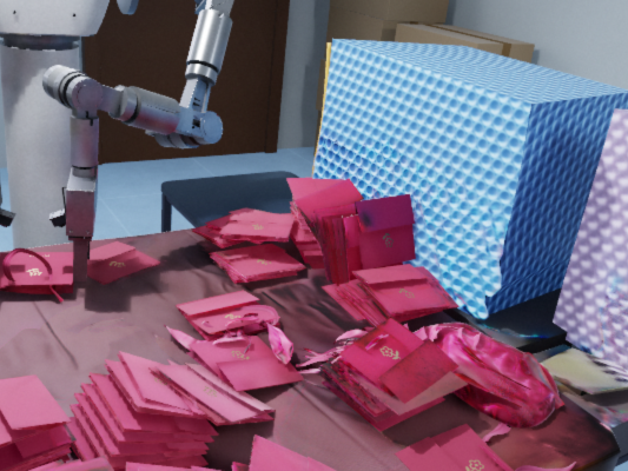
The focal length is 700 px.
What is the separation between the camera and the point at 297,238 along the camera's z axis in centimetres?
144.5

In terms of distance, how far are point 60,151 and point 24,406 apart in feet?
2.721

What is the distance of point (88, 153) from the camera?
1194 millimetres

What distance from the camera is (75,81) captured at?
115.1 cm

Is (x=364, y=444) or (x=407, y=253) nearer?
(x=364, y=444)

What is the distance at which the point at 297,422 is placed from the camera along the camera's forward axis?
3.274 ft

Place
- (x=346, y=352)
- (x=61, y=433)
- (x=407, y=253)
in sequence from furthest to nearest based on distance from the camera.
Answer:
1. (x=407, y=253)
2. (x=346, y=352)
3. (x=61, y=433)

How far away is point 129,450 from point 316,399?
310 mm

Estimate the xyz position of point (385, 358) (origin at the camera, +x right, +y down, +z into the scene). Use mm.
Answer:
(107, 184, 1043)

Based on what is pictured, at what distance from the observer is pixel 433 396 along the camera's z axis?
3.259 feet

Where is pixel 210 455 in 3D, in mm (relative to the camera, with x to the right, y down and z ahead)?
(-136, 288, 918)

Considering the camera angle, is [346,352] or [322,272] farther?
[322,272]

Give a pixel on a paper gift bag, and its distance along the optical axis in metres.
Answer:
(21, 274), 1.246 metres

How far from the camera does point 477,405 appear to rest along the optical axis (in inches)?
41.87

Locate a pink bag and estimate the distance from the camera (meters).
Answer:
(224,316), 1.223 meters

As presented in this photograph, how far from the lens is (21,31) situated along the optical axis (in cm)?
138.0

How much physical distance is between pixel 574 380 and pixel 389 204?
476 millimetres

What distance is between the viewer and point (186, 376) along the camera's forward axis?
3.187 feet
